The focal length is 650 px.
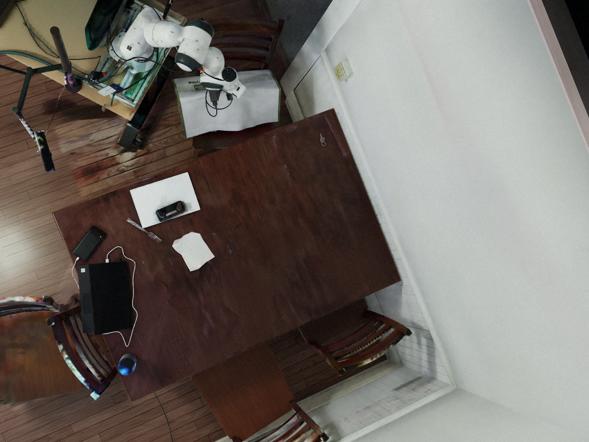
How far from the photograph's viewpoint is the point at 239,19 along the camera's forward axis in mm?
3207

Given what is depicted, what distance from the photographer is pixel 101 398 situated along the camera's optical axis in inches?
150.85

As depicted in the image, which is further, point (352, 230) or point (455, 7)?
point (352, 230)

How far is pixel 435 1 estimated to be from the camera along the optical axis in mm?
2174

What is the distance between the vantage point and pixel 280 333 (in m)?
3.31

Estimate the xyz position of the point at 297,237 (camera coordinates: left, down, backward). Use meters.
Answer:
(-0.018, 0.087, -3.369)

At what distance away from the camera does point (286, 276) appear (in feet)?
10.96

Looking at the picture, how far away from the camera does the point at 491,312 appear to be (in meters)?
2.66

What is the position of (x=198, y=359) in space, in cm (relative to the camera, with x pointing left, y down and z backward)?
(47.9, 68.9, -321.9)

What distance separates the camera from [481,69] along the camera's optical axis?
6.817ft

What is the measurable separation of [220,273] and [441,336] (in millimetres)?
1162

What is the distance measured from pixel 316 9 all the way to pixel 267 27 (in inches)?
44.93

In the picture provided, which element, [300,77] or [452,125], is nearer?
[452,125]

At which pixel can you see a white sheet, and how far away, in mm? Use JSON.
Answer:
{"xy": [198, 248], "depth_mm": 3255}

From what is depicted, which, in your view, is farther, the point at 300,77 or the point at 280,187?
the point at 300,77

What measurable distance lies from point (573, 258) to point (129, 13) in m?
2.40

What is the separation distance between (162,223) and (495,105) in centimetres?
178.1

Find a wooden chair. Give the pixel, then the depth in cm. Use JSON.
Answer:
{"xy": [237, 379], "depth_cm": 356.5}

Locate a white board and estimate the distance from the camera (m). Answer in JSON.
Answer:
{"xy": [165, 196], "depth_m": 3.236}

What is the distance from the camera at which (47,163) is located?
2.66 metres
